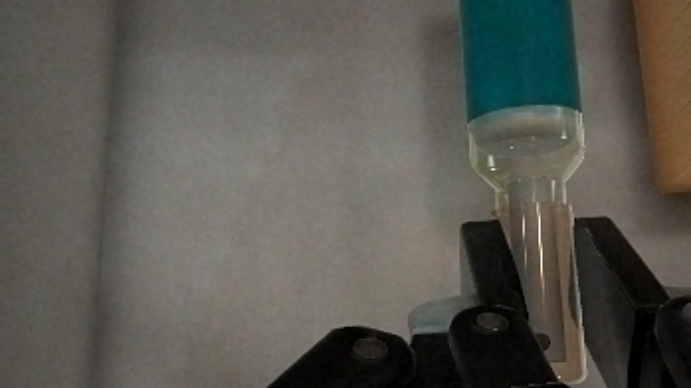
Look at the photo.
Operator: Pixel (319, 189) — depth? No need to be exact.
Robot: ~23 cm
Operator: how far away is pixel (686, 335) from the camera in this shot
No need to be exact.
Robot: ~12 cm
Operator: I need to know if pixel (139, 28) is closer than 20 cm to the camera. Write 1 for yes and 0 for no.
Robot: 0
Operator: From pixel (319, 189), how far is pixel (497, 30)? No need to be exact.
Robot: ~8 cm
